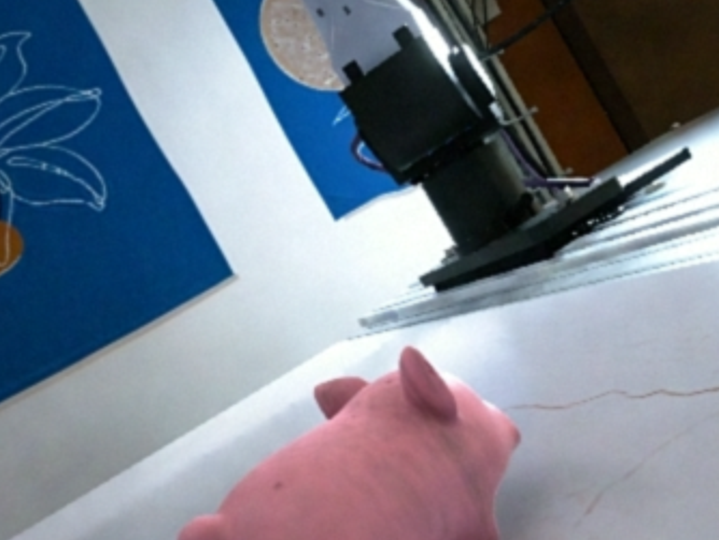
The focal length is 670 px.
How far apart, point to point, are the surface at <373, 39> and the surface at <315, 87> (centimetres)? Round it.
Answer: 40 cm
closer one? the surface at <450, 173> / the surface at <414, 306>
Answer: the surface at <450, 173>
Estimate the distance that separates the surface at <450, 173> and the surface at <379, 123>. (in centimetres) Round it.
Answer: 6 cm
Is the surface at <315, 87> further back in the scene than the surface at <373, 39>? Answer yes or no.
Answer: yes
